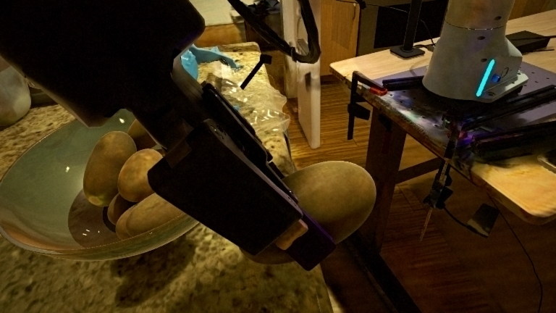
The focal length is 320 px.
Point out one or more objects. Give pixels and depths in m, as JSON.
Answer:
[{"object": "white panel", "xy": [309, 119], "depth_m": 1.937}]

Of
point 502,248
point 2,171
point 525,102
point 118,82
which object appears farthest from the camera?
point 502,248

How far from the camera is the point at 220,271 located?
375 millimetres

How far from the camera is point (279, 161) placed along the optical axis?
1.728 feet

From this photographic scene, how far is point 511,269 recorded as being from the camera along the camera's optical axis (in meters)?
1.306

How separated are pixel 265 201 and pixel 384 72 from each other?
0.897 m

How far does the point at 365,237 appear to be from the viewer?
1294 mm

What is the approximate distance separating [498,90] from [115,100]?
2.530 feet

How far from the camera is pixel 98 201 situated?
0.423 meters

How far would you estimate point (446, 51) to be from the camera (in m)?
0.655

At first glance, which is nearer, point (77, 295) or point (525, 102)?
point (77, 295)

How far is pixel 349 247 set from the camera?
56.80 inches

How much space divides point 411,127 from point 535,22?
2.864 feet

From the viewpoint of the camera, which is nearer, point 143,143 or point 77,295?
point 77,295

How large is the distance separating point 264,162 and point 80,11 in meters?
0.089

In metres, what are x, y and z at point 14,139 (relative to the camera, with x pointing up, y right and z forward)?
(0.034, -0.531, 0.638)

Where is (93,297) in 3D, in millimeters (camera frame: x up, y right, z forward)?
(-161, -210, 361)

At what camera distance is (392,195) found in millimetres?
1101
